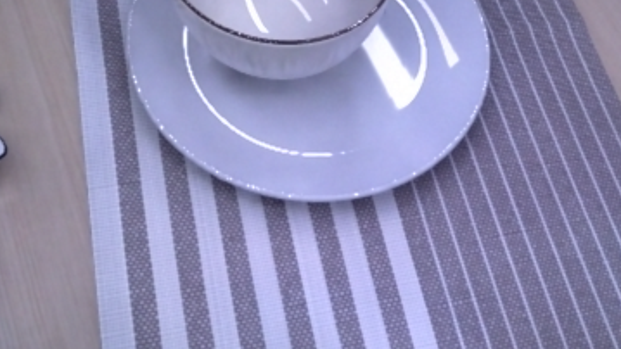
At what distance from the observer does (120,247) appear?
0.385 m

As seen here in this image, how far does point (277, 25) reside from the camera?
1.404 feet

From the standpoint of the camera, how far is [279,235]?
1.296ft

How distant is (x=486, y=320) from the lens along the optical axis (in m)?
0.384

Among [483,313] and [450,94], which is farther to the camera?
[450,94]

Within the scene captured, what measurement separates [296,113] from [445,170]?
0.086 m

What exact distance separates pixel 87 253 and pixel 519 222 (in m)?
0.217

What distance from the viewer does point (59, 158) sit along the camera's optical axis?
0.407 metres

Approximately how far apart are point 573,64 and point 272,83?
0.603ft

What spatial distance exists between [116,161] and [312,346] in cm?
13.6

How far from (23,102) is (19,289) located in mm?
101

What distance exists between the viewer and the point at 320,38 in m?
0.352

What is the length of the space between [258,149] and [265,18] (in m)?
0.076

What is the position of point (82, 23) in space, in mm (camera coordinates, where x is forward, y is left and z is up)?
(442, 126, 84)

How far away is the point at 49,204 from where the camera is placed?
39.5cm

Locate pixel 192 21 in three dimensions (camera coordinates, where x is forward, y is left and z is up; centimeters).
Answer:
(36.4, 5.4, 7.1)

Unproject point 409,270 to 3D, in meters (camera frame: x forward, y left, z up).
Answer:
(0.392, -0.049, -0.048)

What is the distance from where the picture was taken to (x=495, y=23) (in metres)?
0.470

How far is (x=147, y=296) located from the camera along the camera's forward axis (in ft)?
1.233
